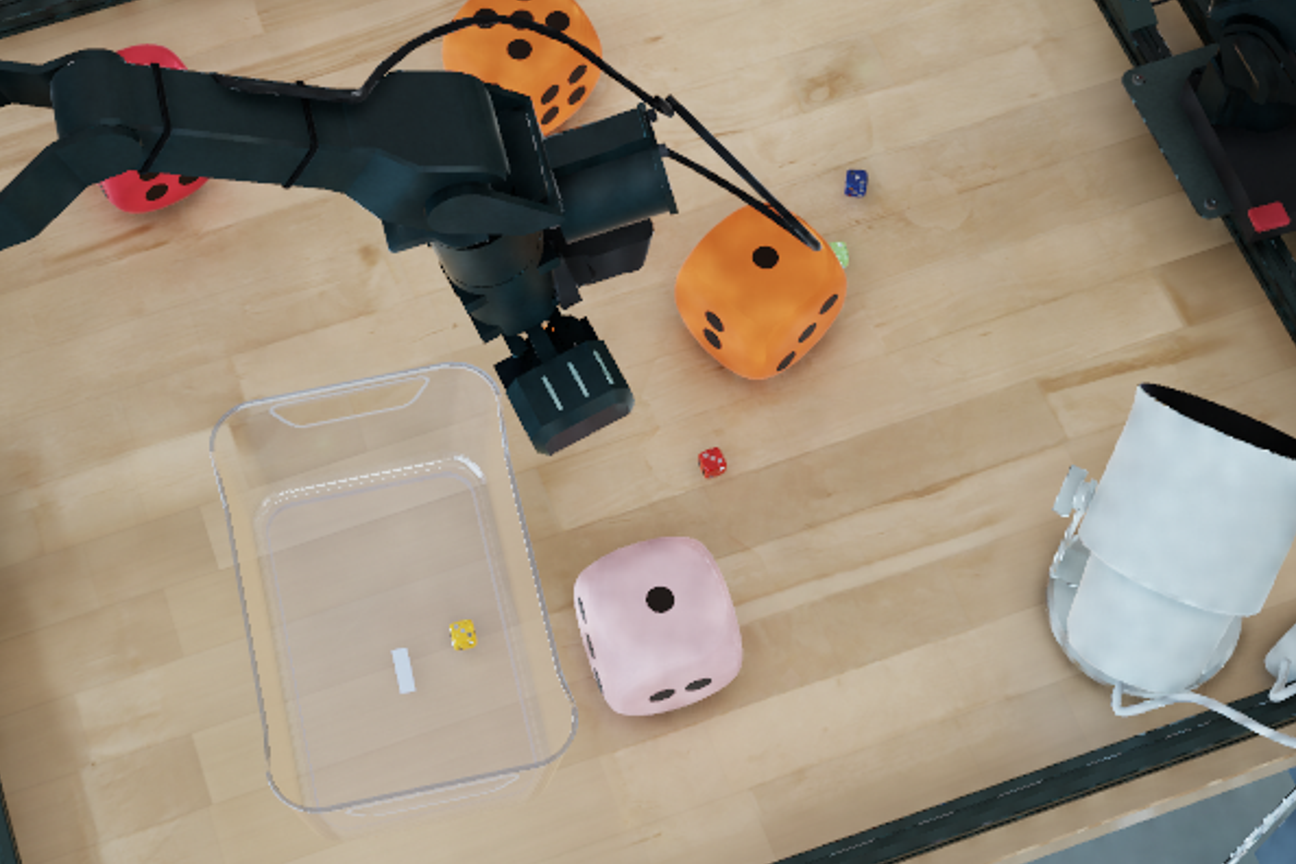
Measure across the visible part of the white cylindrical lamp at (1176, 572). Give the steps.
Real size ≈ 17.8 cm
Edge pixels: (1176, 391), (1176, 702)
Apparent size = 702 - 391 = 311 px
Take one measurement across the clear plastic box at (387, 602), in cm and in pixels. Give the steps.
Real size ≈ 17.0 cm
Edge pixels: (247, 631), (538, 573)
Apparent size = √((538 - 247)² + (631 - 573)²) = 297 px
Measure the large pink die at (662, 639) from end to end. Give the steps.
Real size ≈ 10.1 cm
Edge pixels: (632, 545), (684, 704)
Apparent size = √((684 - 632)² + (704 - 545)²) = 167 px
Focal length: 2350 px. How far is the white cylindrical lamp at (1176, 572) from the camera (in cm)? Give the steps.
Depth = focal length × real size / apparent size = 2350 × 17.8 / 311 = 134.5 cm
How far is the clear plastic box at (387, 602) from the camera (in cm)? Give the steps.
Depth = focal length × real size / apparent size = 2350 × 17.0 / 297 = 134.5 cm
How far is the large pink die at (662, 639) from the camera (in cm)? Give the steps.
Depth = focal length × real size / apparent size = 2350 × 10.1 / 167 = 142.1 cm
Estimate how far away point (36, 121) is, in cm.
159.5
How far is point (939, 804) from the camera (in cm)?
135.4
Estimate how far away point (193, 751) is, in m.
1.382
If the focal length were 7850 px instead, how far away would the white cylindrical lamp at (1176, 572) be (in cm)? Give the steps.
Depth = focal length × real size / apparent size = 7850 × 17.8 / 311 = 449.3 cm
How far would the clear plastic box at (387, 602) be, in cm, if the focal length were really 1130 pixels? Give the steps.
Depth = focal length × real size / apparent size = 1130 × 17.0 / 297 = 64.7 cm
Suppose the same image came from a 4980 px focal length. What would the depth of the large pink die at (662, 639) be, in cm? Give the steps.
Depth = focal length × real size / apparent size = 4980 × 10.1 / 167 = 301.2 cm
